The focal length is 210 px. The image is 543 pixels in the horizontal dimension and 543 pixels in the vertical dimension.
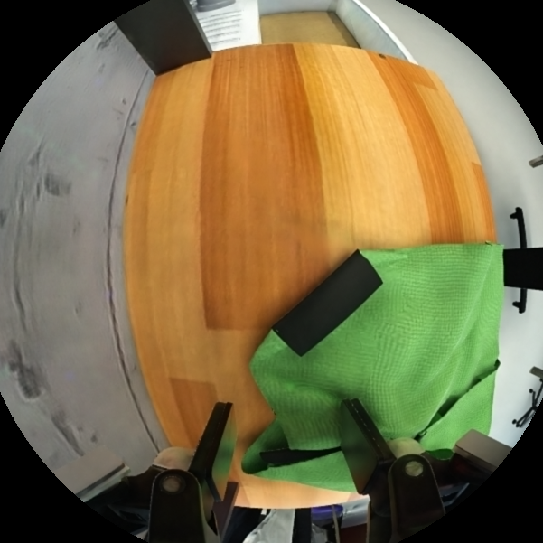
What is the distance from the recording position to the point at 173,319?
95 mm

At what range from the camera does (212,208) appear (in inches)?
3.64

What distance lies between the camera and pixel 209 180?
92 mm

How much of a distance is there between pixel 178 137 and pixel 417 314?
0.156 meters

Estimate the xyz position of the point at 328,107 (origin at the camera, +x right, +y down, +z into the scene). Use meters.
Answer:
(0.032, -0.092, 0.087)

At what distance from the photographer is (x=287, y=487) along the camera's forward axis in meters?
0.096

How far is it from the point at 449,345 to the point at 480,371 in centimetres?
7.9

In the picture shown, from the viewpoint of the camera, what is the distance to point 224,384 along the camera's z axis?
0.095 metres

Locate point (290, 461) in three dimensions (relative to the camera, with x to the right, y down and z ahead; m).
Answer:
(0.010, 0.103, 0.077)

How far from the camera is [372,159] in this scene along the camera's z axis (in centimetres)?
8.7

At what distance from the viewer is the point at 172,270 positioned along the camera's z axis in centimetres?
9.5

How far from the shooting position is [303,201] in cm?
9.0

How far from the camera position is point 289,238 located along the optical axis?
91mm

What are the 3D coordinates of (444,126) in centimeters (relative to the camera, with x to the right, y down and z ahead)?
(12.2, -10.3, 8.2)

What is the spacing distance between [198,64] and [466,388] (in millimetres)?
303

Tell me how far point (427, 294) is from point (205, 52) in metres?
0.212

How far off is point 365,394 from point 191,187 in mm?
131

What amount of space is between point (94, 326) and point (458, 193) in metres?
0.216

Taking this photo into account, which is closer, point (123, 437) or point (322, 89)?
point (123, 437)
